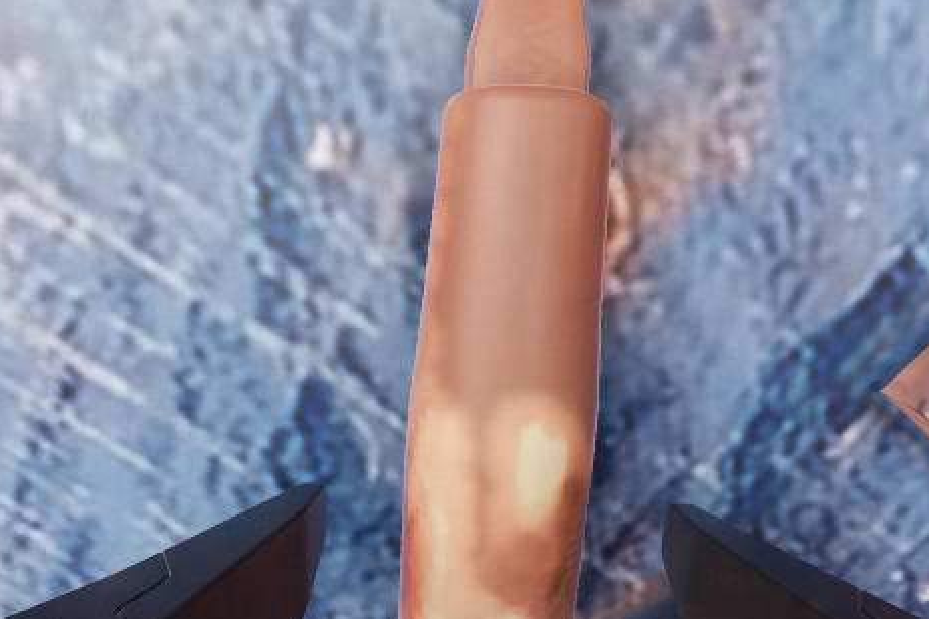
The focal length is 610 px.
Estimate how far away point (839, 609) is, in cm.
6.9
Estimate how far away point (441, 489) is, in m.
0.096
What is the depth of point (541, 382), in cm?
9.1
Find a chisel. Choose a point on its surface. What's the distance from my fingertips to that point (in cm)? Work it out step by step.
Where the fingertips would meet: at (494, 522), depth ≈ 11.0 cm
Chisel: at (523, 435), depth ≈ 9.2 cm
Ahead = object depth - fingertip depth = 9.2 - 11.0 = -1.8 cm
Right of the fingertips ≈ 0.3 cm
Down from the fingertips ≈ -1.8 cm
Straight-line distance = √(ahead² + right² + down²) = √((-1.8)² + 0.3² + (-1.8)²) = 2.6 cm
